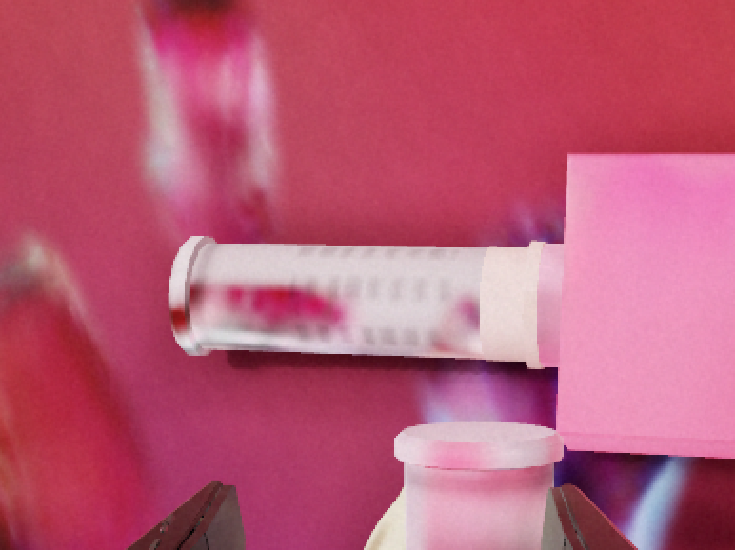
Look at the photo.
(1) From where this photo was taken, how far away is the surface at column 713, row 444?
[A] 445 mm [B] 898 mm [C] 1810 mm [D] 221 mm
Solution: D
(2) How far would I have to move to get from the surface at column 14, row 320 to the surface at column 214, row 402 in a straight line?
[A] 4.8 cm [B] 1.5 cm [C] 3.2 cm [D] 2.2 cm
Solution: A
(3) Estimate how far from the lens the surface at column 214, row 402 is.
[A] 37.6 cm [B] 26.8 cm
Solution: B
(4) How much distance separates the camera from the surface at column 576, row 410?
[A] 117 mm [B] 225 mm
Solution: B
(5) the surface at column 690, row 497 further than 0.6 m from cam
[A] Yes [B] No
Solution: B
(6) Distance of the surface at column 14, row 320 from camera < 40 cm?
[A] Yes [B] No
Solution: A
